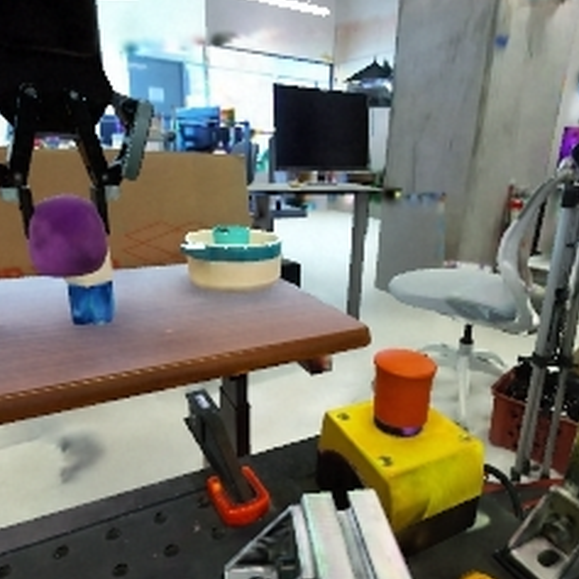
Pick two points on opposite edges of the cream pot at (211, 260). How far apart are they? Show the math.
True size ~ 11.3 cm
Edges: (188, 261), (280, 261)
Apparent size = 280 - 188 = 92 px
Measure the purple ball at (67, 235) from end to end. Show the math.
True size ~ 6.0 cm
Edges: (67, 196), (67, 278)
Apparent size = 278 - 196 = 82 px
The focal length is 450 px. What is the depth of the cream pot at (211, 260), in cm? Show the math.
Depth = focal length * true size / apparent size = 450 * 11.3 / 92 = 55.3 cm
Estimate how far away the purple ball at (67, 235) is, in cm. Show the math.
Depth = focal length * true size / apparent size = 450 * 6.0 / 82 = 32.9 cm
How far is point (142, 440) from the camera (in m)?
1.517
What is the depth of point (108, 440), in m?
1.512
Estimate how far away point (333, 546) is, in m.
0.196
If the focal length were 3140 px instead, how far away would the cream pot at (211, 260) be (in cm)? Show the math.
Depth = focal length * true size / apparent size = 3140 * 11.3 / 92 = 385.7 cm
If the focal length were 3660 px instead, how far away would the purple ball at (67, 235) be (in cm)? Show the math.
Depth = focal length * true size / apparent size = 3660 * 6.0 / 82 = 267.8 cm
